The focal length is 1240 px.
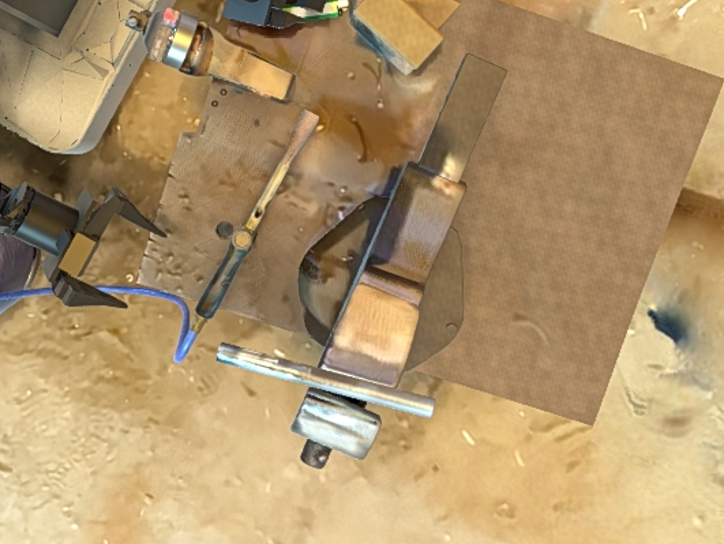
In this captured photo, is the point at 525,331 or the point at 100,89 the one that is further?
the point at 100,89

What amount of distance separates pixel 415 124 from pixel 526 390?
37.3 cm

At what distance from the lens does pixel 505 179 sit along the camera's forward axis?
1572 millimetres

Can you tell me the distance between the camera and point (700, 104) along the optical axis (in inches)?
61.03

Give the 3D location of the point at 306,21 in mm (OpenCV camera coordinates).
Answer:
(-68, -305, 1498)

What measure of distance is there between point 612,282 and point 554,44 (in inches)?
12.37

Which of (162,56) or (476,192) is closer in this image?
(162,56)

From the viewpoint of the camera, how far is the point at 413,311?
1464mm

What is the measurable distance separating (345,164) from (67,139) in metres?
0.854

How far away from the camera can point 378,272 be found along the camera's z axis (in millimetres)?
1488

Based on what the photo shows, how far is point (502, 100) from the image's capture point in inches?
61.12

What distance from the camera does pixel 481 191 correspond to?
1576 millimetres

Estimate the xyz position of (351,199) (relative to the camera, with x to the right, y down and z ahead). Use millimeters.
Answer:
(-14, -92, 1578)

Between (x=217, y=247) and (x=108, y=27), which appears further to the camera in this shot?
(x=108, y=27)

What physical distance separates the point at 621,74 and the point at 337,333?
1.595 ft

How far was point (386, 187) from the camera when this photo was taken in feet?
5.168

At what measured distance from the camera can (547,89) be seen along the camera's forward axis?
1549mm

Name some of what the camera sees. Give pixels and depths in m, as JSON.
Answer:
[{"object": "blue gas hose", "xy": [190, 336], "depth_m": 1.571}, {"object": "ball bearing", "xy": [187, 29], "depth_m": 1.367}, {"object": "vise", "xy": [359, 311], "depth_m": 1.451}, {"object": "gas torch", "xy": [218, 281], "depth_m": 1.556}]
